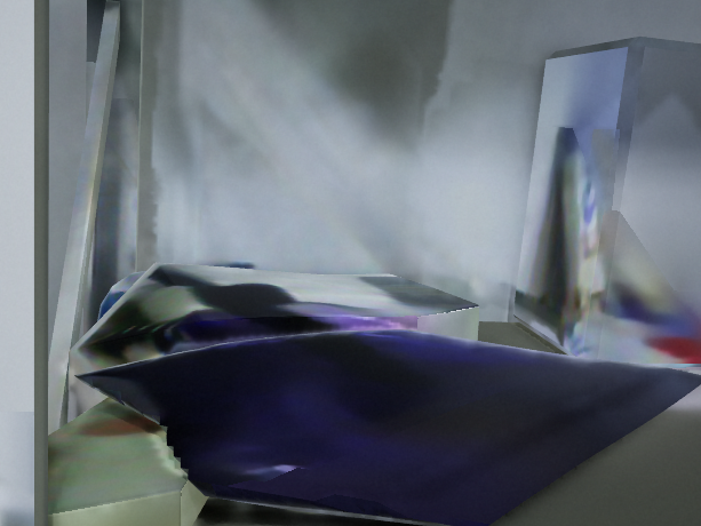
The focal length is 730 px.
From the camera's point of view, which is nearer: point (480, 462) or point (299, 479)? Point (299, 479), I think.
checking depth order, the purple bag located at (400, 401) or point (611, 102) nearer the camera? The purple bag located at (400, 401) is nearer the lens.
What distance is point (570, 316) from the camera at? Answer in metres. Estimated at 0.725 metres.
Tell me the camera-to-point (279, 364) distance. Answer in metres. Depth: 0.470 metres.
